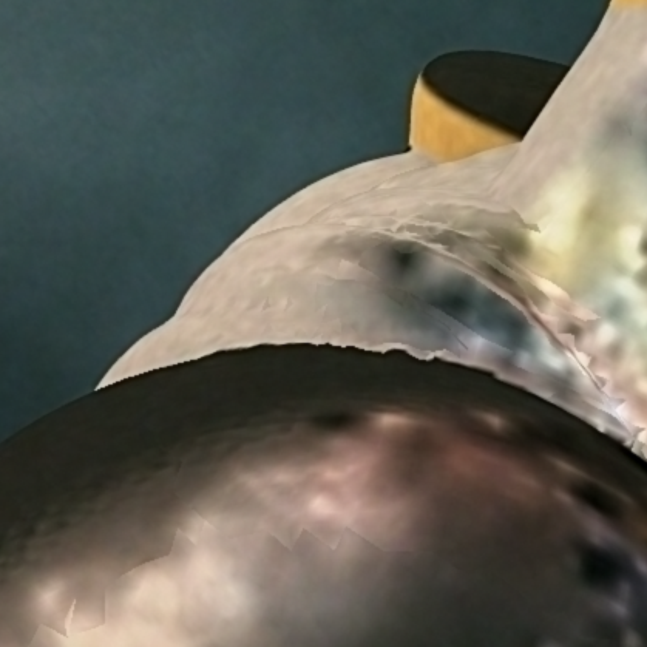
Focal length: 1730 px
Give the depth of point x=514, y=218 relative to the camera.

Its depth is about 0.156 meters.

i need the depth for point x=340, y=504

Estimated at 0.116 meters.

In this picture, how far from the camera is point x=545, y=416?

I'd estimate 0.131 meters.

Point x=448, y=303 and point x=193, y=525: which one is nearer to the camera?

That would be point x=193, y=525.

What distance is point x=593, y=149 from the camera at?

Its depth is about 0.155 meters.

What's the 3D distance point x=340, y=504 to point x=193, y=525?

~0.010 meters

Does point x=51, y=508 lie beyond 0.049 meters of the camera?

Yep

